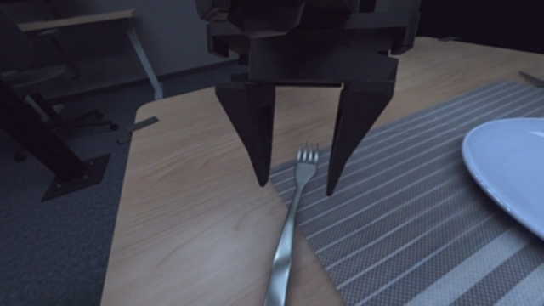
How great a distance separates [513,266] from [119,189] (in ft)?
5.133

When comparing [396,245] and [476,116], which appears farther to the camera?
[476,116]

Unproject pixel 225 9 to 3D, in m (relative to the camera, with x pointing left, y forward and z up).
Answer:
(0.061, 0.261, 0.189)

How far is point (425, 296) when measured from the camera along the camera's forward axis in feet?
0.412

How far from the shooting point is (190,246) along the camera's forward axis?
0.166 metres

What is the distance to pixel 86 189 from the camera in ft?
4.092

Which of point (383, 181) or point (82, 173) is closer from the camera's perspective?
point (383, 181)

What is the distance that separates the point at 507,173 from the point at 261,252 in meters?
0.240

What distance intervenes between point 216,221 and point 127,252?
0.076 m

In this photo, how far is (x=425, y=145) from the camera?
0.231 metres

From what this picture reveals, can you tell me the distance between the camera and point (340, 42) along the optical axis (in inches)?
3.60

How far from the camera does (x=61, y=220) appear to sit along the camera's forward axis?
1.084 m

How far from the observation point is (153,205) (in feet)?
0.666

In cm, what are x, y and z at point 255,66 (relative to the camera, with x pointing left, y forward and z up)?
(0.8, 10.1, 4.4)

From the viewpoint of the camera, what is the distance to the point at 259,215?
0.183 metres

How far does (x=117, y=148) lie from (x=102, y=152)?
0.354 ft

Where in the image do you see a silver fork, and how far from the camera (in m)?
[286, 242], 0.150 m

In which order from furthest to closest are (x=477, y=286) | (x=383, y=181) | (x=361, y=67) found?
(x=383, y=181), (x=477, y=286), (x=361, y=67)
